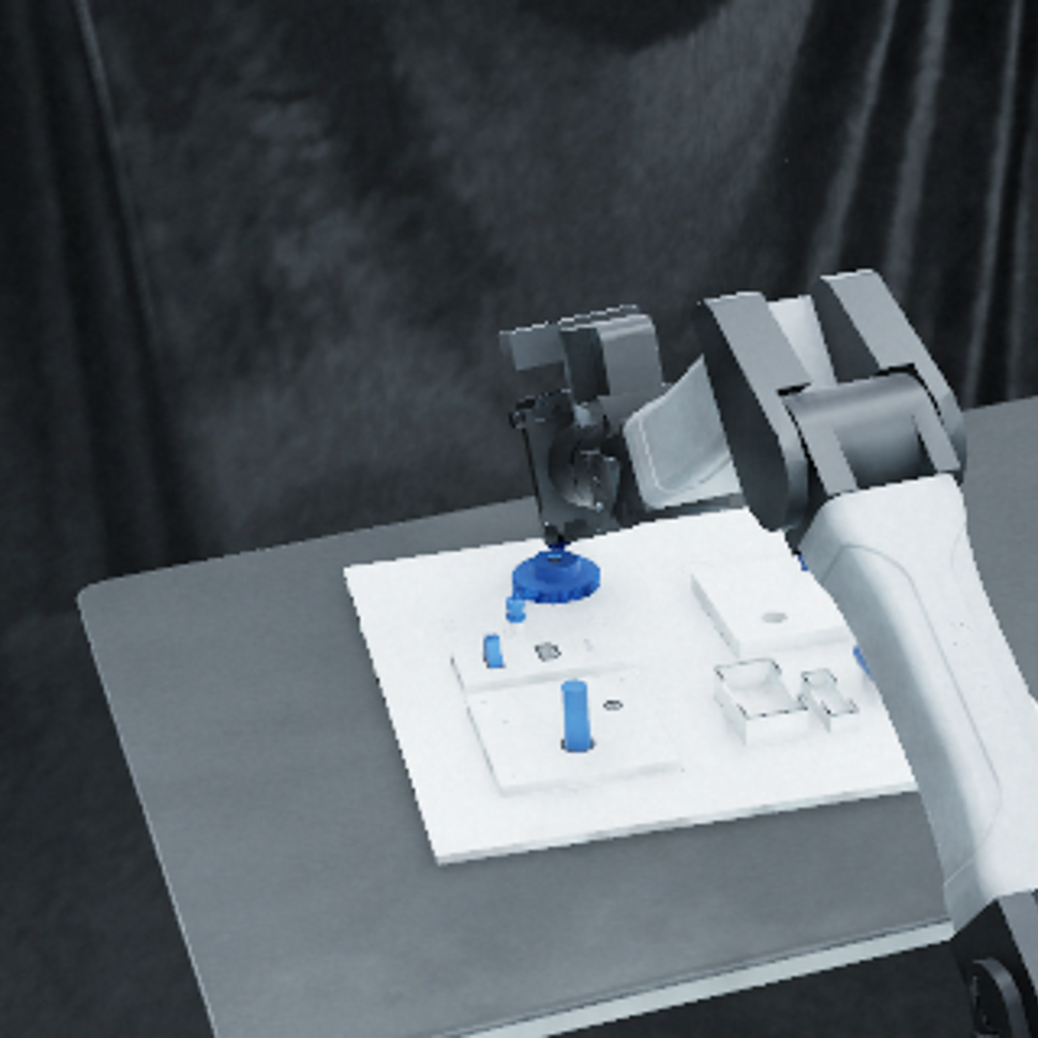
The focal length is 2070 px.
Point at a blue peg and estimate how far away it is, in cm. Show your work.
Location: (572, 712)
Edges: (575, 678), (575, 751)
Span in the image = 751 − 678 = 73 px
Physical span ≈ 4.6 cm
Depth = focal length × physical span ÷ span in the image = 2070 × 4.6 ÷ 73 = 130.4 cm
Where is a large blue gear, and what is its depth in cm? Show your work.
Location: (579, 575)
Edges: (512, 577), (600, 577)
Span in the image = 600 − 512 = 88 px
Physical span ≈ 6.1 cm
Depth = focal length × physical span ÷ span in the image = 2070 × 6.1 ÷ 88 = 143.5 cm
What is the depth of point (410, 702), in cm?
134.6
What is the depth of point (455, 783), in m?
1.253
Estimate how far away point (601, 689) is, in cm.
131.7
